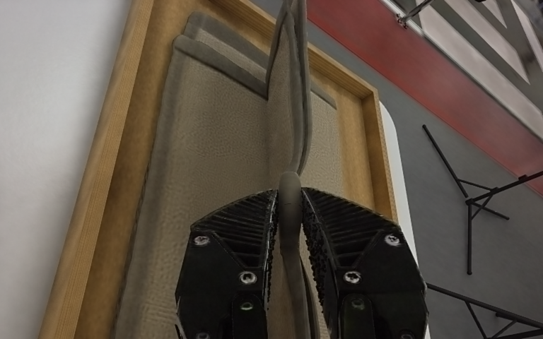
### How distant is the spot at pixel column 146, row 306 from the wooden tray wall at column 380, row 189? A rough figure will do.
Approx. 26cm.

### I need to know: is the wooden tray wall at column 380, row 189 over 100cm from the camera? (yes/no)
No.

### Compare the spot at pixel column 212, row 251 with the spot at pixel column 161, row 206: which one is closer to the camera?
The spot at pixel column 212, row 251.

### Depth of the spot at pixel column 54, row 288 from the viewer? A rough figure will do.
Approx. 21cm.

